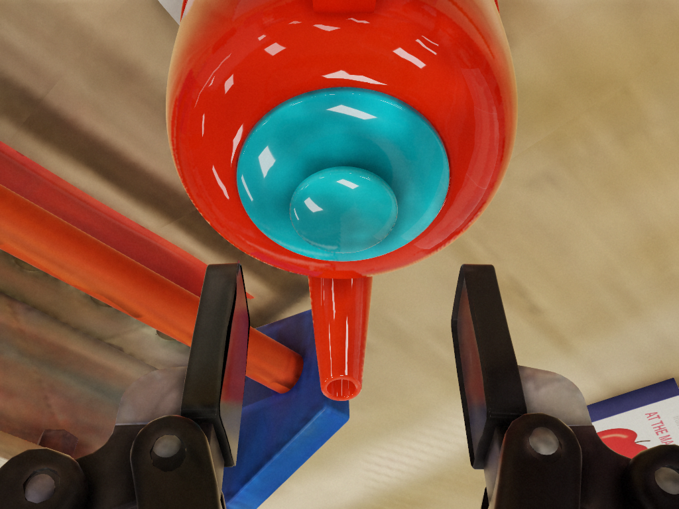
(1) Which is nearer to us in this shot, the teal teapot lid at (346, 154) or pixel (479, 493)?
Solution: The teal teapot lid at (346, 154) sits closer.
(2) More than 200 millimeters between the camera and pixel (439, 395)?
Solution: yes
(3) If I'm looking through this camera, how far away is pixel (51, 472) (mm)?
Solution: 98 millimeters or so.
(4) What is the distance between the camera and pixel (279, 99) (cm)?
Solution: I'd say 15.2 centimeters.
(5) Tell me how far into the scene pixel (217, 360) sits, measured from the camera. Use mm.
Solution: That's 116 millimeters.
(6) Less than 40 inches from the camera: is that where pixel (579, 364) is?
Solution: yes
